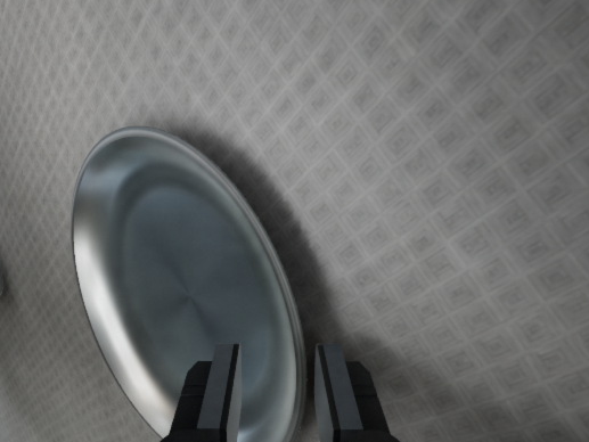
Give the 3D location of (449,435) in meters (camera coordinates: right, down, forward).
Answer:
(0.043, 0.060, 0.145)

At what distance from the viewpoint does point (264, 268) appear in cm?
17.0

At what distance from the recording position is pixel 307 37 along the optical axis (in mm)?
142

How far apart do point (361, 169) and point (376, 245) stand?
2.2 centimetres

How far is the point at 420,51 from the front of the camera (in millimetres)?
122

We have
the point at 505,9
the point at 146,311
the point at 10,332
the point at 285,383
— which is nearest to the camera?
the point at 505,9

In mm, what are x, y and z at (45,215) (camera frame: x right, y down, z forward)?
(-143, -3, 284)

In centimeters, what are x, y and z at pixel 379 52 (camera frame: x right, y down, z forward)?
(2.2, -4.3, 12.9)

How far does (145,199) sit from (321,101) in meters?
0.10

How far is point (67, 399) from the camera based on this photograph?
33.1 centimetres

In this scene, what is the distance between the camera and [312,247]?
16.0 cm

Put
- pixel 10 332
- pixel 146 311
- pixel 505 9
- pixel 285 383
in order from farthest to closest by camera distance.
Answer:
pixel 10 332 → pixel 146 311 → pixel 285 383 → pixel 505 9

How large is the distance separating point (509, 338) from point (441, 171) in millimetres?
44

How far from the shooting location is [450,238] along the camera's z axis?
0.13 m

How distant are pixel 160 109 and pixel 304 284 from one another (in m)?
0.09

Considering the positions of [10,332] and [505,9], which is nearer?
[505,9]

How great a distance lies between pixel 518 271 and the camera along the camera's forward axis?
0.397ft

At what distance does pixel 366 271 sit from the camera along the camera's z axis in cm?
14.9

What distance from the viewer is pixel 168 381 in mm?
231

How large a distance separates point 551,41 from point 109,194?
17.6 centimetres

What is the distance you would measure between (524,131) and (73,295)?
255mm

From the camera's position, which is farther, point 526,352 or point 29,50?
point 29,50

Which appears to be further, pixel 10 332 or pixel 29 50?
pixel 10 332
